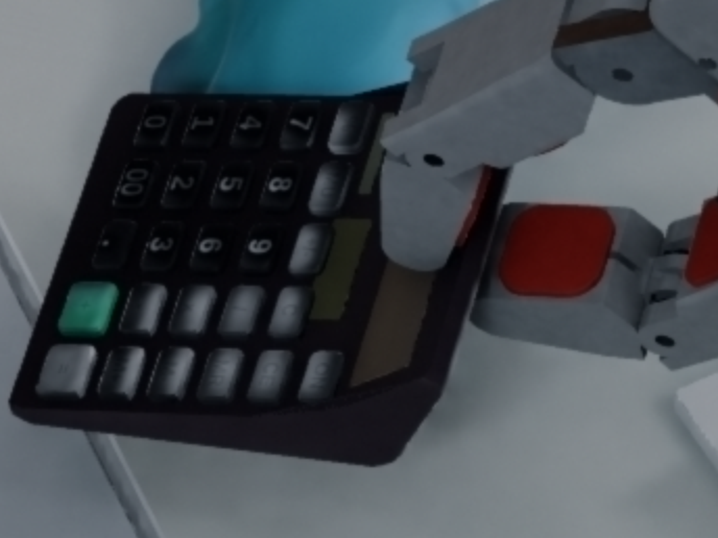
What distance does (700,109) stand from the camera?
177.7 centimetres

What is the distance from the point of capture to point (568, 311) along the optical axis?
1.587 metres

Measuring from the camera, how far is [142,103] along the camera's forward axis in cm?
168.7

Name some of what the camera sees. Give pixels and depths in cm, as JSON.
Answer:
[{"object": "dark calculator", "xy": [253, 247], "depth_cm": 163.4}]

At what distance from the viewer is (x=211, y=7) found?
1759 millimetres

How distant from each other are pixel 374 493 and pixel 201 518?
5.2 centimetres

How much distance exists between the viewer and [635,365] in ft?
5.630

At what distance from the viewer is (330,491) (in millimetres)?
1687

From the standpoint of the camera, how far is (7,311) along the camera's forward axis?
1.730 metres

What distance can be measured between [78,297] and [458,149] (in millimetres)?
160

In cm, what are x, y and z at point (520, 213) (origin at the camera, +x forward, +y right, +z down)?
(160.5, 4.6, -1.6)

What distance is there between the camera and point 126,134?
5.517 ft

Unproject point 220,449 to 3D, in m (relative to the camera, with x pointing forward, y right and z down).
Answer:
(1.695, -0.042, 0.054)

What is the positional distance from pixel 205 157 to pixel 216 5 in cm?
10.5
